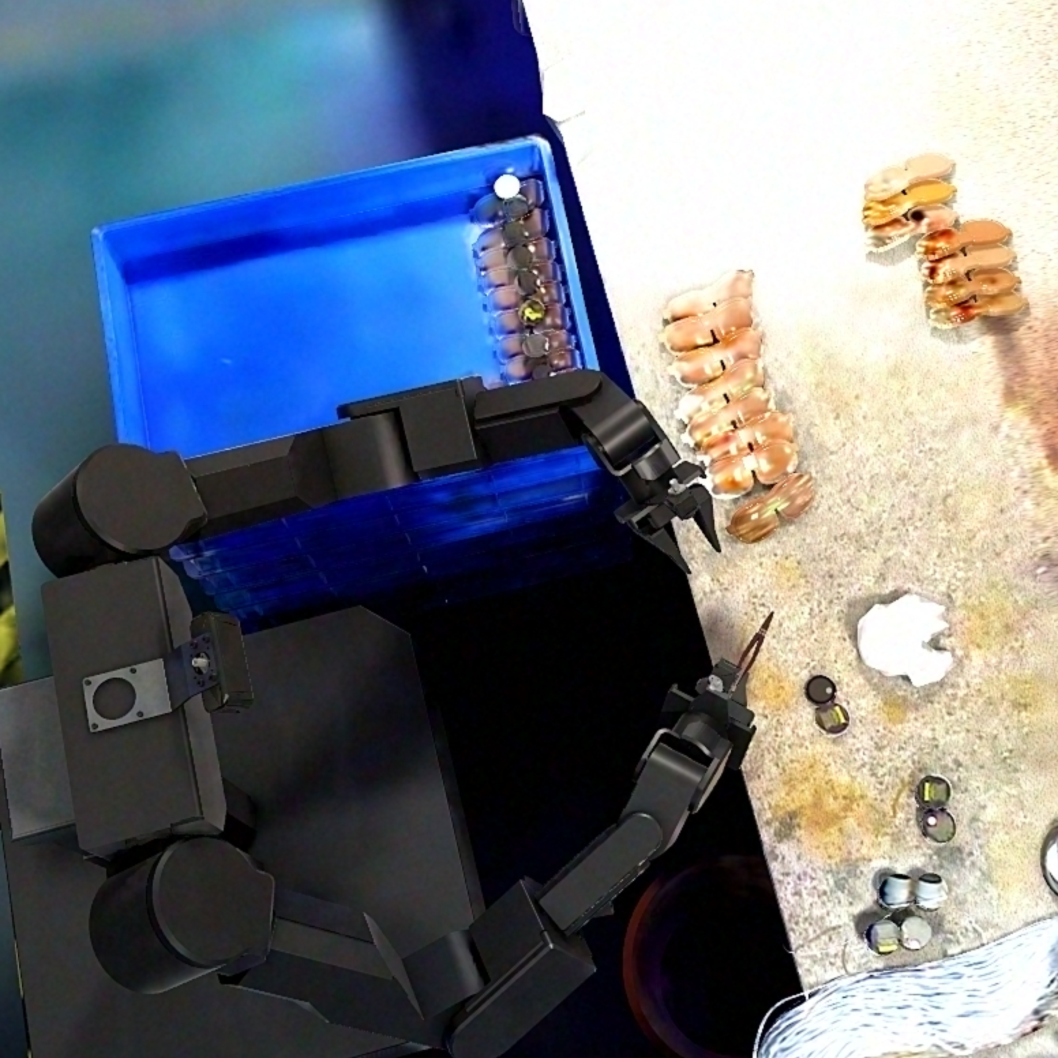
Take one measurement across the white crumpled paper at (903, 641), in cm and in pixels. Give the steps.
Actual size: about 9.9 cm
Edge pixels: (895, 601), (913, 685)
Apparent size = sqrt((913 - 895)^2 + (685 - 601)^2) = 86 px
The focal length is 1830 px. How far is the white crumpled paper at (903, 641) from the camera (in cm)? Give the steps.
Distance = focal length * actual size / apparent size = 1830 * 9.9 / 86 = 210.7 cm
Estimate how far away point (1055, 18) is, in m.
2.46
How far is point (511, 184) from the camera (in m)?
2.43
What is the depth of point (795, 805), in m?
2.09
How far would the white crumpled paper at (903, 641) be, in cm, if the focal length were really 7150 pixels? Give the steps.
Distance = focal length * actual size / apparent size = 7150 * 9.9 / 86 = 823.1 cm
